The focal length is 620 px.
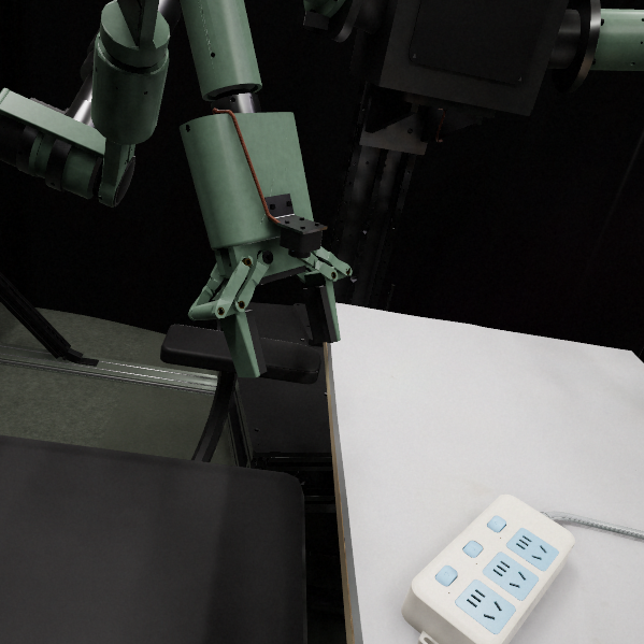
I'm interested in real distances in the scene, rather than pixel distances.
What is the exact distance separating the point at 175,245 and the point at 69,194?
348mm

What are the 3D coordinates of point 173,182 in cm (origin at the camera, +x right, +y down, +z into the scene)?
(-43.7, -41.2, 181.7)

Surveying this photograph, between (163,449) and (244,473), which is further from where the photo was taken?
(163,449)

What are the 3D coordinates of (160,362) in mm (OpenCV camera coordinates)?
(-491, 124, 1874)

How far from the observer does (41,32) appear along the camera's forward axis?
1.643m

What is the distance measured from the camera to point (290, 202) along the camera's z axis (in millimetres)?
477

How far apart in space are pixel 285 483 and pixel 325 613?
1.613 ft

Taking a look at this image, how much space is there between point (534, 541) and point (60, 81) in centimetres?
173.6

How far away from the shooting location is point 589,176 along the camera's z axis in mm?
1751

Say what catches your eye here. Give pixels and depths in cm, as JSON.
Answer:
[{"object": "white power strip", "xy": [473, 574], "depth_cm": 45.2}]

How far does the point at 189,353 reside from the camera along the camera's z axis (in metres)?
0.859

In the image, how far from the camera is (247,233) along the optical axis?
45.4cm

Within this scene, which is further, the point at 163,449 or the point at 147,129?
the point at 163,449

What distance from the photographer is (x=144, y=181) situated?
6.028ft

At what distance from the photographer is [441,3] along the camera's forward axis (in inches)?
35.42

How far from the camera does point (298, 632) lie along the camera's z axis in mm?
647

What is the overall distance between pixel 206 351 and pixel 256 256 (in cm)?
42.6

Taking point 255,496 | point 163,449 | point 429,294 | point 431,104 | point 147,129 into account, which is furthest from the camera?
point 429,294
